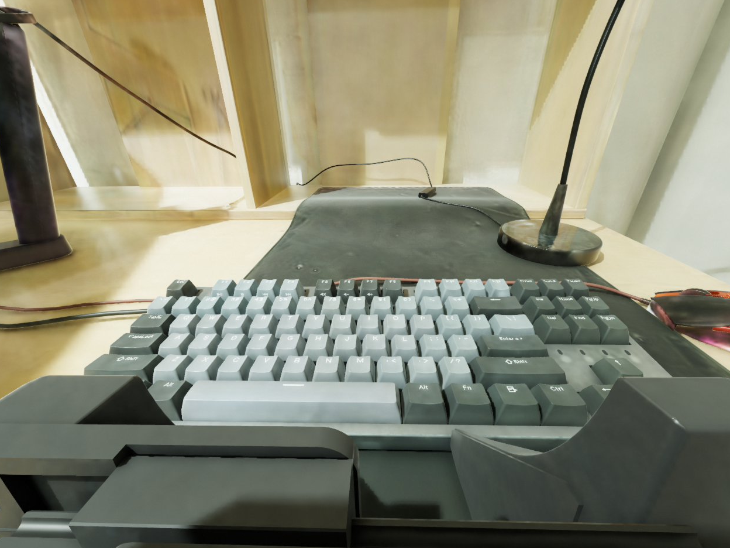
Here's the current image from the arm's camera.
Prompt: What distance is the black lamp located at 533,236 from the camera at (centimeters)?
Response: 37.4 cm

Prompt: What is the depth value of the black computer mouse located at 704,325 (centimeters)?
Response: 21.9 cm

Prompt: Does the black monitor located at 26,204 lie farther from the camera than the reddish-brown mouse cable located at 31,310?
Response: Yes

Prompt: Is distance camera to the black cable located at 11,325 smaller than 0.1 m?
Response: No

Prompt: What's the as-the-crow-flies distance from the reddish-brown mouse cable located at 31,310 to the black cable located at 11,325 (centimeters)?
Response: 3.0 cm

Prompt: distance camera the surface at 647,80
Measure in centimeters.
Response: 66.1 cm

